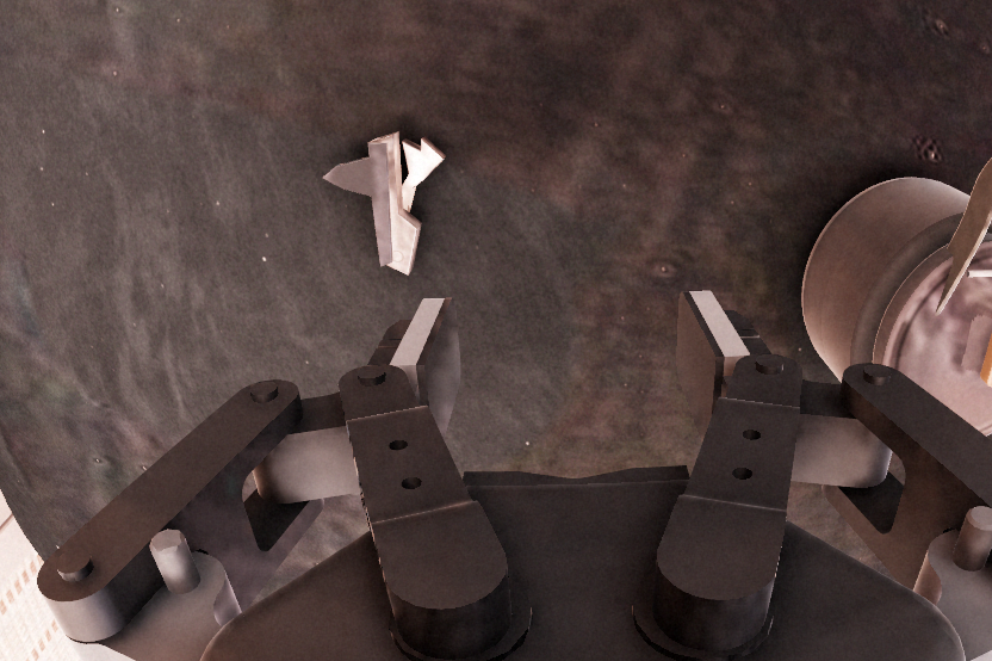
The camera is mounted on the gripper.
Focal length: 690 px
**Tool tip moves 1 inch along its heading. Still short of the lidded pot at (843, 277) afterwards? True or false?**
True.

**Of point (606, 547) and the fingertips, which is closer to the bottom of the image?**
Point (606, 547) is closer to the bottom edge than the fingertips.

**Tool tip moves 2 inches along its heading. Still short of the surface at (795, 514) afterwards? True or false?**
True.

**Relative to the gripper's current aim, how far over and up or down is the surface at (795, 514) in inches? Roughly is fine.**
5 inches right and 6 inches down should do it.

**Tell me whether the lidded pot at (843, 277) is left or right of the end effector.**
Right, judging by the image.

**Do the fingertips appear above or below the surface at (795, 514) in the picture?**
In the picture, the fingertips are above the surface at (795, 514).

